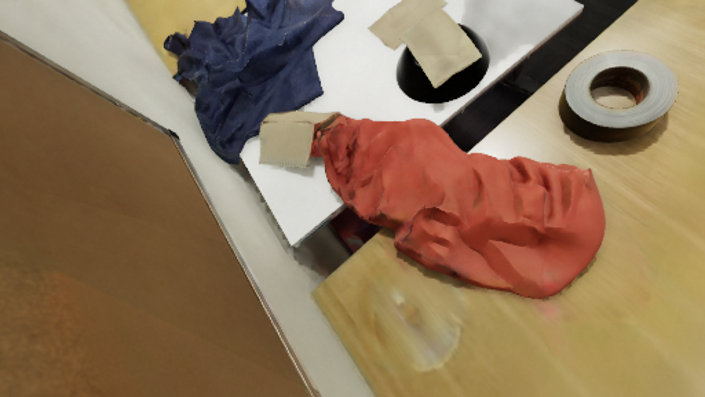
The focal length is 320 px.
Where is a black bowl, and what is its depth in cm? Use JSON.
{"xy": [408, 77], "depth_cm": 67.6}
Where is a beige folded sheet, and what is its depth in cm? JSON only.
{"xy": [295, 149], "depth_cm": 71.9}
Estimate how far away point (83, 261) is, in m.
0.266
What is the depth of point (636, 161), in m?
0.506
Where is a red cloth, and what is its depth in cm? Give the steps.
Position in the image: (467, 212)
Edge pixels: (323, 163), (600, 248)
Size in pixels = √((600 − 323)² + (248 − 163)²) = 290 px
Actual size ≈ 49.8 cm
Distance from the camera = focal length × actual size ÷ size in pixels = 320 × 49.8 ÷ 290 = 55.0 cm
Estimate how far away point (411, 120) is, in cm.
59.6
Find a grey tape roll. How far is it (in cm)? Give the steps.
Position in the image: (640, 80)
Edge pixels: (618, 49), (618, 141)
Size in pixels = 141 − 49 = 92 px
Actual size ≈ 15.4 cm
Distance from the camera = focal length × actual size ÷ size in pixels = 320 × 15.4 ÷ 92 = 53.6 cm
